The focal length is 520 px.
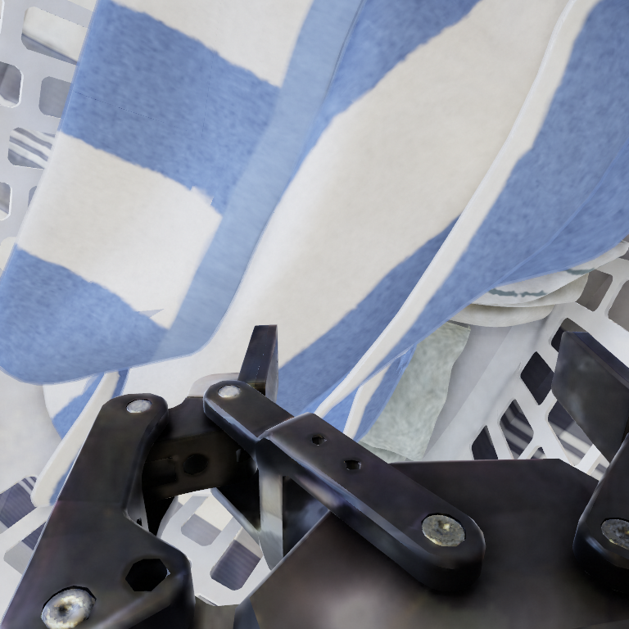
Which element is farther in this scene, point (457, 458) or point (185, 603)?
point (457, 458)

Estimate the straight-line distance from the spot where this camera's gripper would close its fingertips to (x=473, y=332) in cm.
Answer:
22.4

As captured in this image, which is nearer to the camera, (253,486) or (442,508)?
(442,508)

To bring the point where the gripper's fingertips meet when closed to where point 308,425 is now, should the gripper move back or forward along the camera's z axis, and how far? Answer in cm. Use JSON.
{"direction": "back", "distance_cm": 7.7}

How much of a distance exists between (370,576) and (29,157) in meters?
0.51

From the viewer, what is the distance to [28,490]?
545 millimetres

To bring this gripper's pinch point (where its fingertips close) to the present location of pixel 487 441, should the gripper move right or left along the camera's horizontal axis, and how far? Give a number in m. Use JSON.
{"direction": "right", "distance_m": 0.098}

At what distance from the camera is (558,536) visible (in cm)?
8.1

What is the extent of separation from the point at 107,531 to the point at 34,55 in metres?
0.32

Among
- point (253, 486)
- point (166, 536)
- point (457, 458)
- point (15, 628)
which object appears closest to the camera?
point (15, 628)

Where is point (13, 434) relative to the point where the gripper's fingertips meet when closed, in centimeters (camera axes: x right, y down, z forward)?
(-23.1, 7.1, 17.1)

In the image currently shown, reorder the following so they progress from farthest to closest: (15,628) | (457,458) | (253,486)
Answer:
(457,458) > (253,486) > (15,628)

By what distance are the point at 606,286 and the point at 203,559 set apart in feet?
1.00

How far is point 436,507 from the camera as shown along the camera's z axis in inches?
3.07

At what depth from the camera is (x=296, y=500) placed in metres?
0.10

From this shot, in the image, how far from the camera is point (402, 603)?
0.07 m

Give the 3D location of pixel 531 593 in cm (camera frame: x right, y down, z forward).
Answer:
(3.0, 3.8, 7.2)

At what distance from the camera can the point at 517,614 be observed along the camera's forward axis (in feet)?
0.23

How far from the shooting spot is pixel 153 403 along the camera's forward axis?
4.35 inches

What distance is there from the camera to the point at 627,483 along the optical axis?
0.08 meters

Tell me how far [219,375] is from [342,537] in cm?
6.3

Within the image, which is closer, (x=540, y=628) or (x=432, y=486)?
(x=540, y=628)

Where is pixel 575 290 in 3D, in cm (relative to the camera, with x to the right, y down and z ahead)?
(15.3, -1.4, 30.6)

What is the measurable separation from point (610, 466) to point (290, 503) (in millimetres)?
56

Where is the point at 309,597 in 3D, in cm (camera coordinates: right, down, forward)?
(-0.1, 3.8, 7.1)

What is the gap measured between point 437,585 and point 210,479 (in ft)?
0.20

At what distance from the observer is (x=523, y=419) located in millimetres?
370
